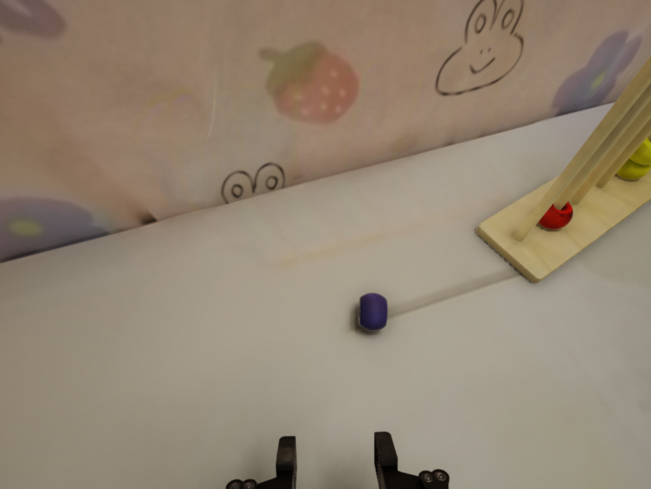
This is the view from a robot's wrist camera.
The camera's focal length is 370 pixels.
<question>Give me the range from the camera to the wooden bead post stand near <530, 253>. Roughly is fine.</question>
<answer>32 cm</answer>
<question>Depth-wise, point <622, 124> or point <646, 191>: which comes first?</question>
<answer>point <622, 124></answer>
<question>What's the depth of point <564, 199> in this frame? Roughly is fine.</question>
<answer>31 cm</answer>
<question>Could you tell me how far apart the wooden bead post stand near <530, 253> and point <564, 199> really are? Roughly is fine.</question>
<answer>5 cm</answer>
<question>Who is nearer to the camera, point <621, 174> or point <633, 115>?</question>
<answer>point <633, 115></answer>
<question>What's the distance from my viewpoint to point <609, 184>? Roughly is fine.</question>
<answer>36 cm</answer>
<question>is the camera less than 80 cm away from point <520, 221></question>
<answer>yes</answer>
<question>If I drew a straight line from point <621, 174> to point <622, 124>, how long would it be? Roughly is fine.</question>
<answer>15 cm</answer>
